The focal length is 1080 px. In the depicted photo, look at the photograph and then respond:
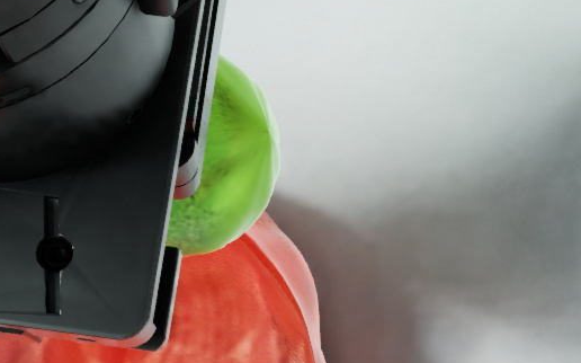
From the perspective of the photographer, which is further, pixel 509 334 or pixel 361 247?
pixel 361 247

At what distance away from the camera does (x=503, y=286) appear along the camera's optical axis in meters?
0.362

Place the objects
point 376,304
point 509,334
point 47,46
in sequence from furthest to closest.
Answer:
point 376,304, point 509,334, point 47,46

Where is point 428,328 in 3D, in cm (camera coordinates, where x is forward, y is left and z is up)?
(37.2, -4.8, -5.1)

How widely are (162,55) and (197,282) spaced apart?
25.7 cm

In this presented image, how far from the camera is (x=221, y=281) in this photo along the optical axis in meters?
0.415

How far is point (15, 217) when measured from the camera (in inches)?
6.76

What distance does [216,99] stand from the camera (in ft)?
0.725

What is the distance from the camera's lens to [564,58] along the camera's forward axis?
371mm

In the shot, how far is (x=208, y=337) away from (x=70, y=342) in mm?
70

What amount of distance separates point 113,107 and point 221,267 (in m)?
0.244

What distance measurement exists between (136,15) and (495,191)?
0.243 m

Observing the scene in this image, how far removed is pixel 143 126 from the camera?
0.176 metres

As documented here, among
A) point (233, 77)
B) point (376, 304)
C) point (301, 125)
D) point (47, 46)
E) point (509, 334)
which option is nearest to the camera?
point (47, 46)

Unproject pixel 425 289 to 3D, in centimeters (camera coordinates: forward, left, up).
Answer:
(37.6, -4.7, -3.8)

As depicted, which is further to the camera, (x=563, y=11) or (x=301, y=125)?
(x=301, y=125)

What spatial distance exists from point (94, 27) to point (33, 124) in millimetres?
21

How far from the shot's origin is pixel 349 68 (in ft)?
1.356

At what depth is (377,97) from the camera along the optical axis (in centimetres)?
40.4

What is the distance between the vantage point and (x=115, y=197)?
0.173 metres

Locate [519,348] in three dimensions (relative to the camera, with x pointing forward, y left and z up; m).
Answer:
(0.355, -0.076, -0.055)

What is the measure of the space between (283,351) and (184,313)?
5.1 cm

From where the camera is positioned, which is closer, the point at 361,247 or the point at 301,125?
the point at 361,247
